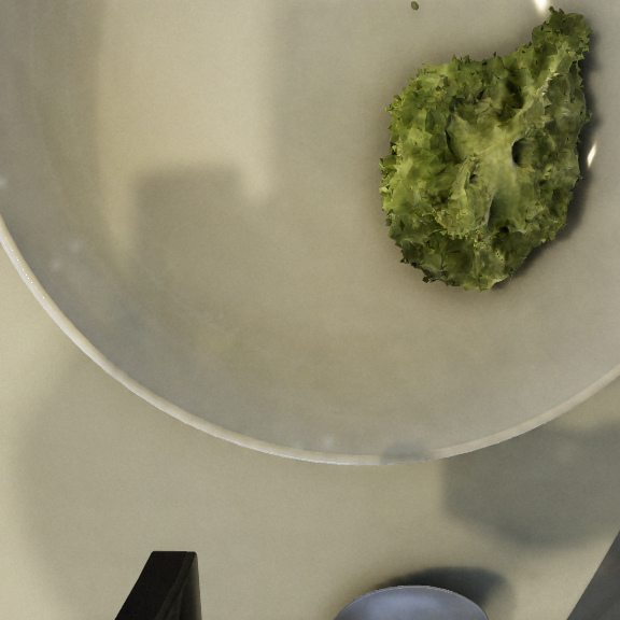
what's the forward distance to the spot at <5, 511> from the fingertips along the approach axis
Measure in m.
0.112 m
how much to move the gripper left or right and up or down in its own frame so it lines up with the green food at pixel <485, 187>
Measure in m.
right: 0.016 m and up: 0.055 m
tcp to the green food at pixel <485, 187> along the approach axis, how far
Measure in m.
0.085 m
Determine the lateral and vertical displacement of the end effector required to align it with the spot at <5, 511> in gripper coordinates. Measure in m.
left: 0.119 m and down: 0.043 m
